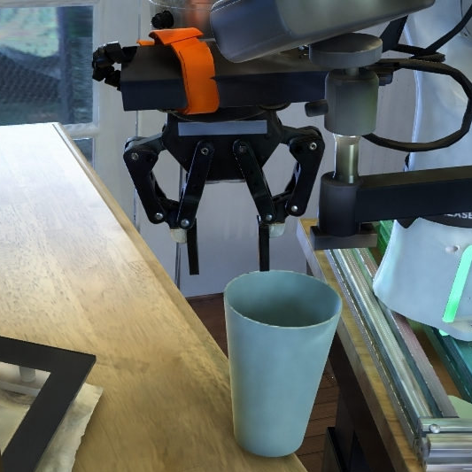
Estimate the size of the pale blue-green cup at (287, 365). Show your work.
Actual size ≈ 14.3 cm
Edges: (280, 270), (294, 451)
Apparent size = √((294 - 280)² + (451 - 270)²) = 182 px
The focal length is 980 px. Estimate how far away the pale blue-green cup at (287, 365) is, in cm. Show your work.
Distance from the camera = focal length · actual size / apparent size = 980 · 14.3 / 182 = 77.0 cm
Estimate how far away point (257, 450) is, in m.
0.771
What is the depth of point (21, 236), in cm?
110.5
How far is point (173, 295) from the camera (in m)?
1.003
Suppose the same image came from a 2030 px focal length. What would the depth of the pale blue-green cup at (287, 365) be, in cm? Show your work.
Distance from the camera = focal length · actual size / apparent size = 2030 · 14.3 / 182 = 159.5 cm
